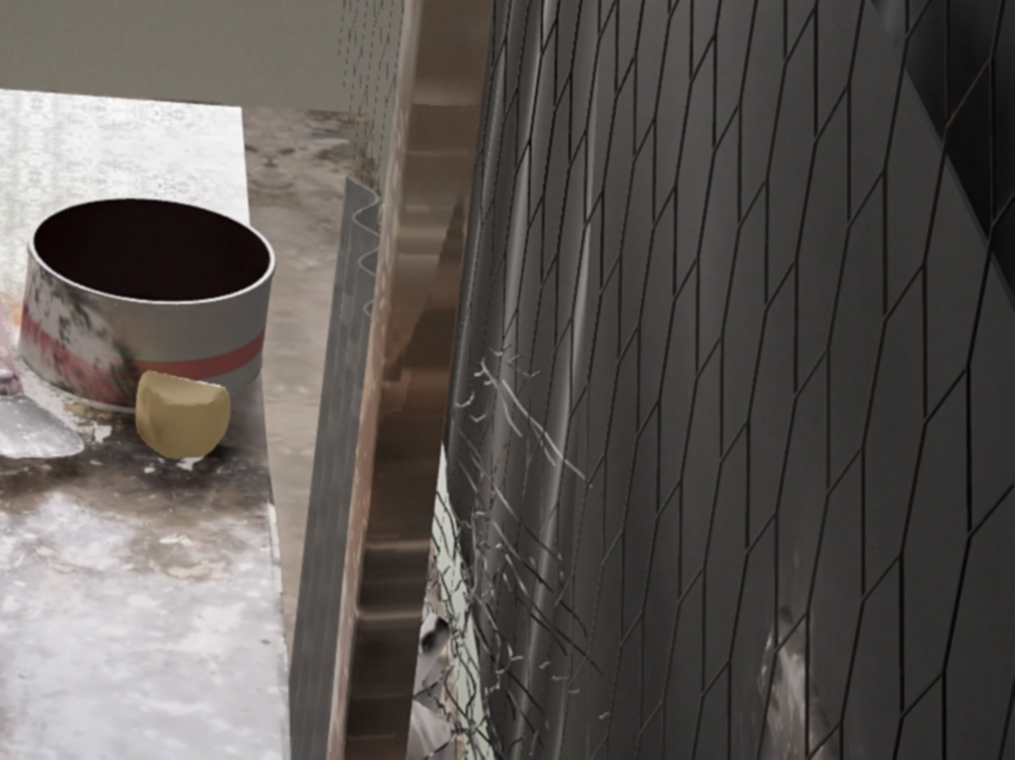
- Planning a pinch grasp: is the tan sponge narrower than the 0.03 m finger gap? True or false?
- false
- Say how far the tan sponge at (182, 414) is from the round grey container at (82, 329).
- about 0.1 m
